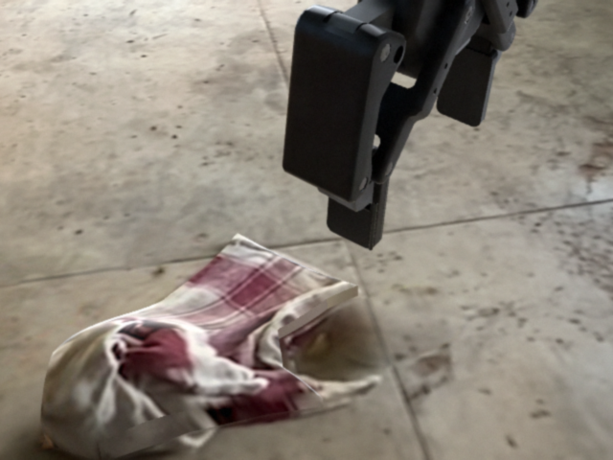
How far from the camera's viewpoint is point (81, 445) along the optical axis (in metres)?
0.62

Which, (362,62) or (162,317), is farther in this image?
(162,317)

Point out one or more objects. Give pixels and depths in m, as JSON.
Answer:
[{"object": "maroon checked cloth", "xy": [88, 409], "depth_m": 0.619}]

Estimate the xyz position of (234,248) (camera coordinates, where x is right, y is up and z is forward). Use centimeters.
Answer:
(-7.0, -1.8, 82.3)

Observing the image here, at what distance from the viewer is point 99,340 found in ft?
2.15

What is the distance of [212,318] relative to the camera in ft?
2.41

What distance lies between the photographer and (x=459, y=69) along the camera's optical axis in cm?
36.5

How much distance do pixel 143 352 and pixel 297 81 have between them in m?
0.43

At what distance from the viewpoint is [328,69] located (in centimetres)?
25.0

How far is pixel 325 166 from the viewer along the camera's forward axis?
27.0 cm

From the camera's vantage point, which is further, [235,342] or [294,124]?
[235,342]

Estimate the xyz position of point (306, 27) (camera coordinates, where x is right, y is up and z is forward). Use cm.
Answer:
(0.0, 5.9, 24.7)

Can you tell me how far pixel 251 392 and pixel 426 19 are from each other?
43.0 cm

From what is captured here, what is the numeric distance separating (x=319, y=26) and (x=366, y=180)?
0.06 metres

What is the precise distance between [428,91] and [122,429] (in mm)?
422

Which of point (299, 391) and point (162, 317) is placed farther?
point (162, 317)

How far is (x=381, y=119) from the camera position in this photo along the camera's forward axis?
28.6 centimetres

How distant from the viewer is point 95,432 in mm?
610
